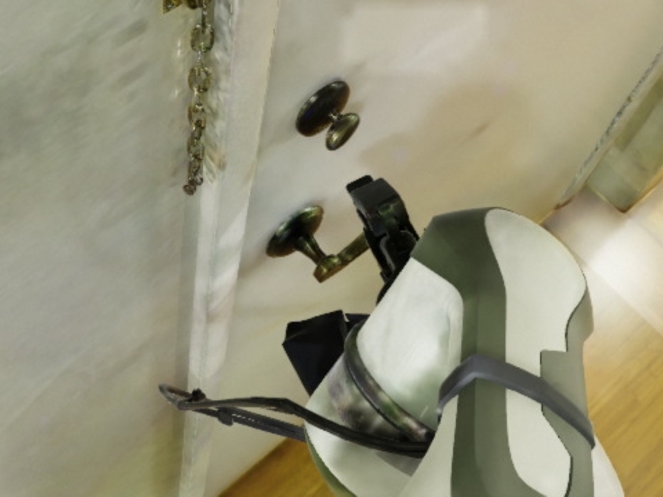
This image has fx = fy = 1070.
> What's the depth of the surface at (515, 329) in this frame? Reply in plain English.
Looks like 47.2 centimetres.
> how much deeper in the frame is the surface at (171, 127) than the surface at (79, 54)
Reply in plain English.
My estimate is 13.2 centimetres.
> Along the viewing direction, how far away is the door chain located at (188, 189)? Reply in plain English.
It's 71.2 centimetres away.
